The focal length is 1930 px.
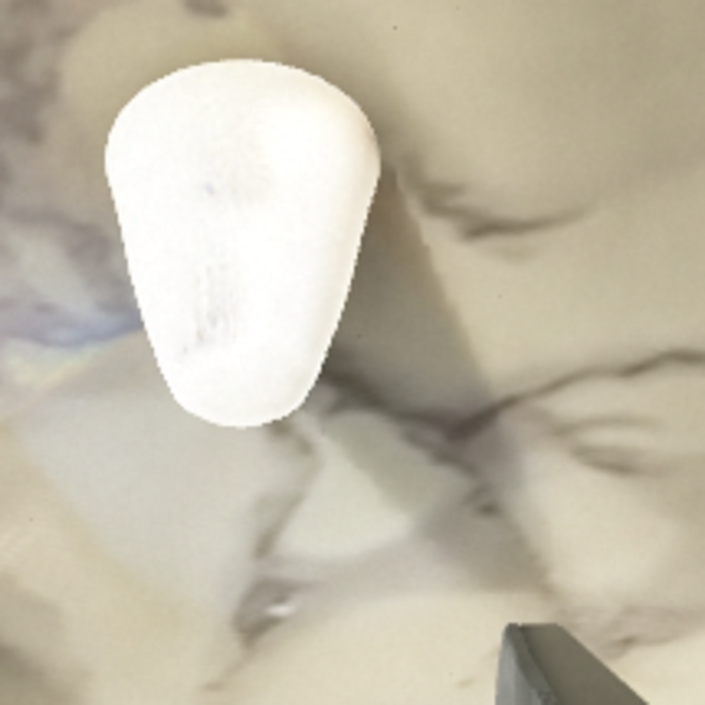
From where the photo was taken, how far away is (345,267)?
177mm

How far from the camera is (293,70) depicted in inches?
7.02

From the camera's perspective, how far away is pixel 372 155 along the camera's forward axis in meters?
0.184

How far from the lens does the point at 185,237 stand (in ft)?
0.560

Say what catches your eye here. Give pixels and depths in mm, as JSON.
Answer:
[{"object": "white bottle cap", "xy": [267, 277], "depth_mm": 169}]

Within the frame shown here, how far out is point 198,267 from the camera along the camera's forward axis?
0.169 meters

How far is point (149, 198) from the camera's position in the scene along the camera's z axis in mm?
175
